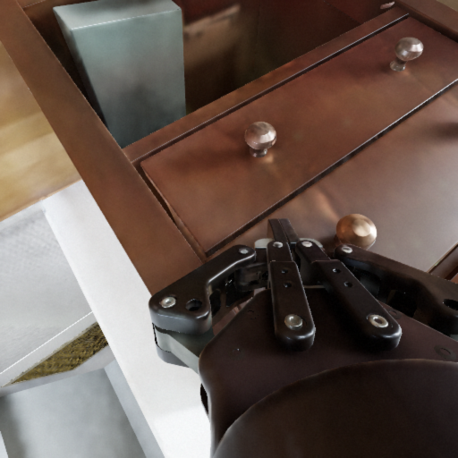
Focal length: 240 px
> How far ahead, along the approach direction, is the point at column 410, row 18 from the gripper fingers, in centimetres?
21.2
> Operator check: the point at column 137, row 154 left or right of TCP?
left
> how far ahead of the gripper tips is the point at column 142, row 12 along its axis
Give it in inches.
10.4
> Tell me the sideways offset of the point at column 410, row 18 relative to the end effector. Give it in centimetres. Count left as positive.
-18.1
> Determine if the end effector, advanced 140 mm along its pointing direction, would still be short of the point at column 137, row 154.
no
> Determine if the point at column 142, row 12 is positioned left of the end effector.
yes
